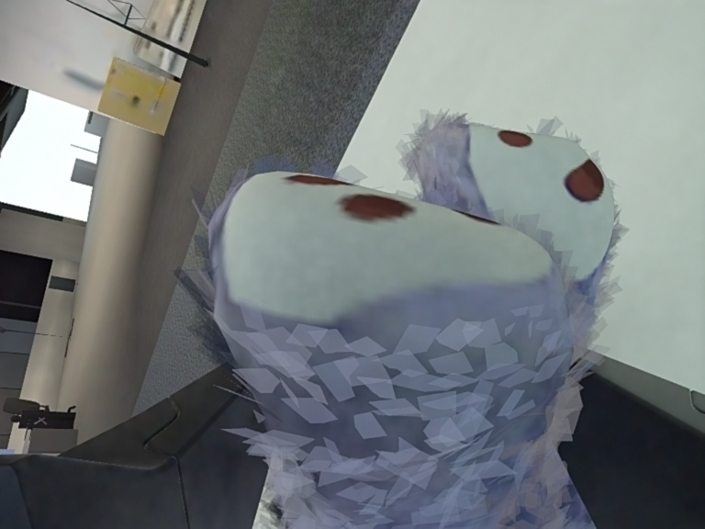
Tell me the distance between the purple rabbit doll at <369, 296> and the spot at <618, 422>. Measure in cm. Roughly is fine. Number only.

5

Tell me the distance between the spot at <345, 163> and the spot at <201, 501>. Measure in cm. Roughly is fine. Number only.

51

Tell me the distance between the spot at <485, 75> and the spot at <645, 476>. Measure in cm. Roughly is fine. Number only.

37

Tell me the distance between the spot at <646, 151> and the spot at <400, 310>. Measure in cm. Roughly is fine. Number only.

26

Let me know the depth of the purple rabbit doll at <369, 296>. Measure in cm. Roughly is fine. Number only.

6

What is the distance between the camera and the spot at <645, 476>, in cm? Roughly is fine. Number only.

7

